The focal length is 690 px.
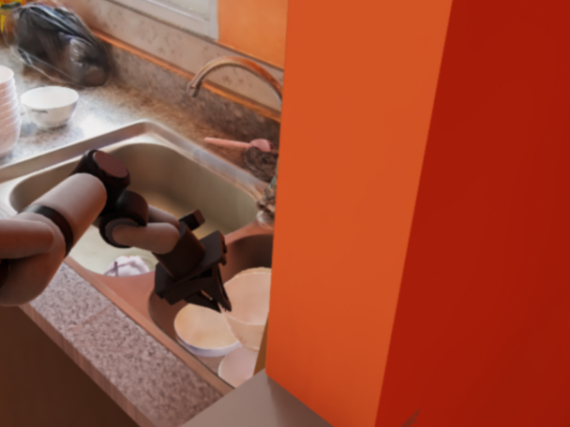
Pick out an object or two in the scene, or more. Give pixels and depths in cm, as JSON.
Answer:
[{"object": "black plastic bag", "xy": [75, 55], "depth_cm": 162.2}, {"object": "white bowl", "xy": [52, 117], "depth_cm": 142.1}, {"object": "steel wool scourer", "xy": [256, 160], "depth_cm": 132.4}]

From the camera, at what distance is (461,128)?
371mm

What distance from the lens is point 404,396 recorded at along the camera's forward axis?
479 mm

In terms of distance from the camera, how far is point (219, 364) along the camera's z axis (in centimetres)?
106.6

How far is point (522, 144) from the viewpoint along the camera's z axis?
1.464 ft

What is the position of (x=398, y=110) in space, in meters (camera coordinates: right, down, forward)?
(0.058, -0.053, 0.353)

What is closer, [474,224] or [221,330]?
[474,224]

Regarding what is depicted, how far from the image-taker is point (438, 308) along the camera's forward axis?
457mm

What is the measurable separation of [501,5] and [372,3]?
0.065 metres

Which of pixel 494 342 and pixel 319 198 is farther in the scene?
pixel 494 342

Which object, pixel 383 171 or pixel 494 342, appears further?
pixel 494 342

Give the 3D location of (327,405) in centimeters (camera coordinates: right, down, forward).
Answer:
(3.0, 13.4, 48.9)

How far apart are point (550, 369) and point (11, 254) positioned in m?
0.588

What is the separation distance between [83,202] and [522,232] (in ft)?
1.448

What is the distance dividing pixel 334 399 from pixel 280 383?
0.178 feet

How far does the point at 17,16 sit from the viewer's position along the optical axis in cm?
166.8

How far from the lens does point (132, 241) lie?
2.727 feet

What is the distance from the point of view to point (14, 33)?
168.8cm
